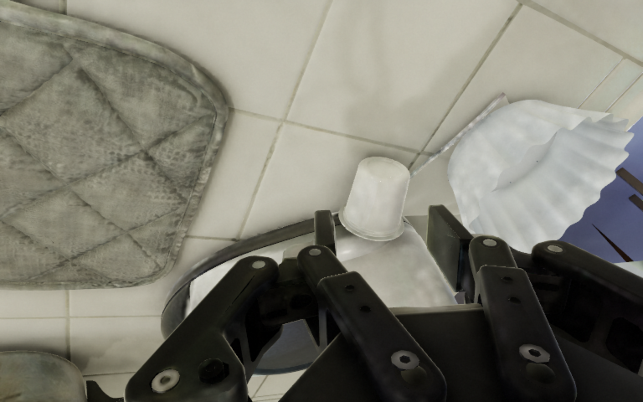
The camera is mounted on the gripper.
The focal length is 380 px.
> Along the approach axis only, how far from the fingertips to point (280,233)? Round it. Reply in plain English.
Close to 4 in.
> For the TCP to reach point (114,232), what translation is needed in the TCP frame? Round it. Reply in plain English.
6 in to the left, 1 in down and 3 in forward from the fingertips.
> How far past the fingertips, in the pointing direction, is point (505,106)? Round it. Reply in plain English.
About 4 in, forward only.
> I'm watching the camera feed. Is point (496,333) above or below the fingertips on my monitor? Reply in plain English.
In the image, point (496,333) is below the fingertips.
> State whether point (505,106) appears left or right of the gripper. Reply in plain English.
For point (505,106), it's right.
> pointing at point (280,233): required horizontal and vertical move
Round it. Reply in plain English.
2 in to the left and 2 in down, then it's aligned.
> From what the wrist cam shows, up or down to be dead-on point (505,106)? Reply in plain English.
I'd say up.
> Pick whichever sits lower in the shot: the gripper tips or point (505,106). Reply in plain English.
In the shot, the gripper tips appear lower than point (505,106).
